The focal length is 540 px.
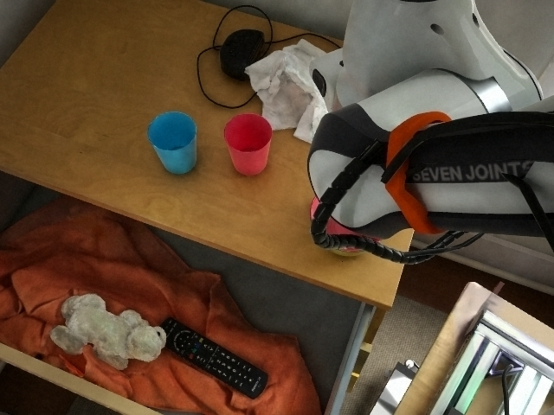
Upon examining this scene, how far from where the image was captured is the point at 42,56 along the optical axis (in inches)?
40.10

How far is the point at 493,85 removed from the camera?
1.231 feet

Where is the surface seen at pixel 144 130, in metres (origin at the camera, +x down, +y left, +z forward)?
(-0.134, 0.230, 0.940)

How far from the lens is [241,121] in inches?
34.16

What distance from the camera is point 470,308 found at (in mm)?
828

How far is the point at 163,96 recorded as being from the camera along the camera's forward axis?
0.98 m

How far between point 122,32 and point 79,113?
204 mm

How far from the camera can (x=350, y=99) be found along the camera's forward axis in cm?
47.6

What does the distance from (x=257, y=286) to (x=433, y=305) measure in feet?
2.41

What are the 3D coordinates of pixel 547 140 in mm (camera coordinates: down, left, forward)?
(-29, -116, 232)

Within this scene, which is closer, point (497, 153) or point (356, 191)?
point (497, 153)

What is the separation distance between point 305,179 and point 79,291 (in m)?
0.46

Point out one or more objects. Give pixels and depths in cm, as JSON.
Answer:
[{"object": "red cup", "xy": [247, 134], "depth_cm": 89.6}, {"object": "black remote control", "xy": [231, 362], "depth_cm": 93.7}, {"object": "white plush toy", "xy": [133, 342], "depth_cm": 88.6}, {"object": "blue cup", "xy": [177, 141], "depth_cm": 91.3}]

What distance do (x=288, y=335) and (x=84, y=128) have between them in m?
0.52

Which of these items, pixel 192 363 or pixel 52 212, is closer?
pixel 192 363

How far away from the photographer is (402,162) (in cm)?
29.8

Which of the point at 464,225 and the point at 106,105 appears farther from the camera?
the point at 106,105

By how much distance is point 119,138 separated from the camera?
0.93 m
